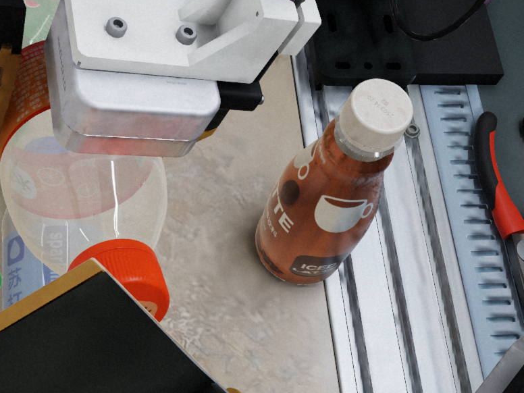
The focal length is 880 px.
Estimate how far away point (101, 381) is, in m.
0.17
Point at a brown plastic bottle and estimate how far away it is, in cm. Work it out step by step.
Position in the image: (329, 219)
Edge pixels: (283, 171), (370, 224)
Size in pixels = √((370 - 283)² + (224 - 171)²) = 102 px
Physical size ≈ 5.4 cm
Depth = focal length × physical size / size in pixels = 880 × 5.4 / 102 = 46.6 cm
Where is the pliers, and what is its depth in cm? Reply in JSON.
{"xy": [499, 205], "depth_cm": 56.2}
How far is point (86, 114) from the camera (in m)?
0.23
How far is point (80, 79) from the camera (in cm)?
22.5
